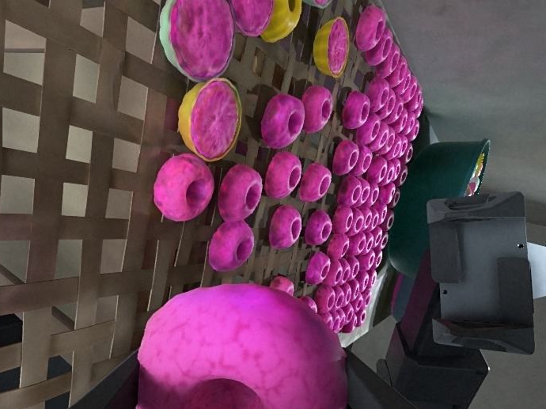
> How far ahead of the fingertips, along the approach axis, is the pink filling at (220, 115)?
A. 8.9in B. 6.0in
A
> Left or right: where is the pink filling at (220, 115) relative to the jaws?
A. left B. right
A
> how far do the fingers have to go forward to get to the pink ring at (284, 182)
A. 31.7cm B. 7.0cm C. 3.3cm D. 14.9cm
A
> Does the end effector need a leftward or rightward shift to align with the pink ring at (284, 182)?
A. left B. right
B
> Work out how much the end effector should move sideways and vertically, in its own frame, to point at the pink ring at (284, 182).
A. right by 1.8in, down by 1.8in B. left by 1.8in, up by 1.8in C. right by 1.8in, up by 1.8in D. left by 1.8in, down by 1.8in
A
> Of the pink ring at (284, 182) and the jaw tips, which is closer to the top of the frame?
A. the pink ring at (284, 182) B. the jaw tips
A
